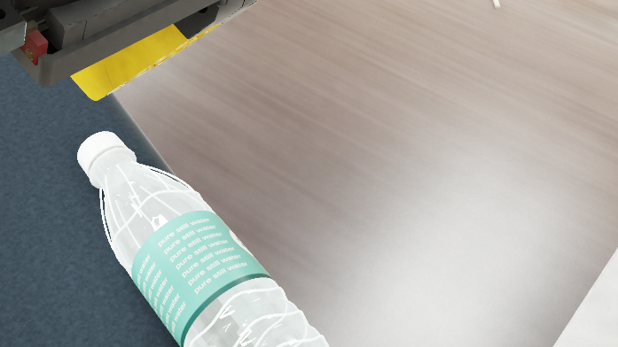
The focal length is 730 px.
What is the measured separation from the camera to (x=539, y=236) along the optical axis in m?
1.116

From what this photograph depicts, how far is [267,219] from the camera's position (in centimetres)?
109.0

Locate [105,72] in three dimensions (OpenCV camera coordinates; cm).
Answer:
(-6.3, -3.1, 22.4)

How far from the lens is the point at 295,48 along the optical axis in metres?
1.392

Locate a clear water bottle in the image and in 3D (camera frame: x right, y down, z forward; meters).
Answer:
[153, 246], at (-0.083, 0.039, 0.387)

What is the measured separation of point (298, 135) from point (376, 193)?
0.172 metres

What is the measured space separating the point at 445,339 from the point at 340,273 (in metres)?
0.170

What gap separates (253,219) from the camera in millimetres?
1088

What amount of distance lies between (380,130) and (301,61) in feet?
0.732

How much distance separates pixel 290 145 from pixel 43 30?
3.502 feet

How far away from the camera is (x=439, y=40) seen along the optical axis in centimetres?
144.9

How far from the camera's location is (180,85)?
1.288 meters

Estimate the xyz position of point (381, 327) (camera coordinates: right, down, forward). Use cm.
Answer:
(9.7, 20.7, 97.7)

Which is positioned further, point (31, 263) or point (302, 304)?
point (302, 304)

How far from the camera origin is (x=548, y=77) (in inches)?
54.90

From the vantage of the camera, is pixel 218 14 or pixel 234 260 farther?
pixel 234 260

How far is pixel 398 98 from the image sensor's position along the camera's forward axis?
1314mm

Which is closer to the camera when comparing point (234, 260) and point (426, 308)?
point (234, 260)
